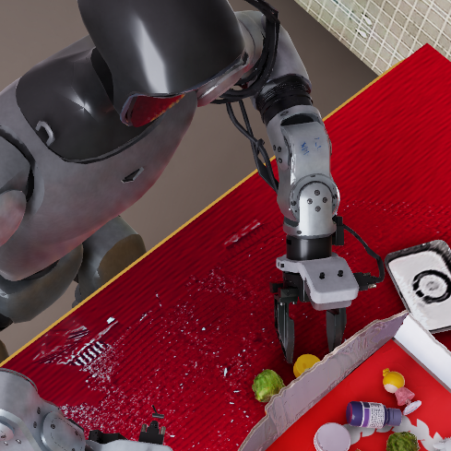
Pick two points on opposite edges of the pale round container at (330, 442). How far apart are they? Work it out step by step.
Real size ≈ 3.8 cm
Edge pixels: (317, 430), (347, 450)
Size in the image = √((347 - 317)² + (450 - 430)²) = 36 px
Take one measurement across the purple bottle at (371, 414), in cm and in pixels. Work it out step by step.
Real size ≈ 4.5 cm
Edge pixels: (346, 413), (388, 416)
Size in the image = √((388 - 346)² + (416 - 413)²) = 42 px
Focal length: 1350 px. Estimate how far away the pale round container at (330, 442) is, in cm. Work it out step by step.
Depth = focal length × real size / size in the image = 1350 × 3.8 / 36 = 142.5 cm
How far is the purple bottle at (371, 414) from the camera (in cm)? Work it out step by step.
Depth = focal length × real size / size in the image = 1350 × 4.5 / 42 = 144.6 cm
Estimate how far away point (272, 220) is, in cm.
159.5
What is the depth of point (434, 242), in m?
1.585
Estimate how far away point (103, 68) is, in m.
1.167
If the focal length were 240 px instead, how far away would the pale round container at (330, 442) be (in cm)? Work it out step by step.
Depth = focal length × real size / size in the image = 240 × 3.8 / 36 = 25.3 cm
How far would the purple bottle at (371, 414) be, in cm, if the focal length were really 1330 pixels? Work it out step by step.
Depth = focal length × real size / size in the image = 1330 × 4.5 / 42 = 142.5 cm
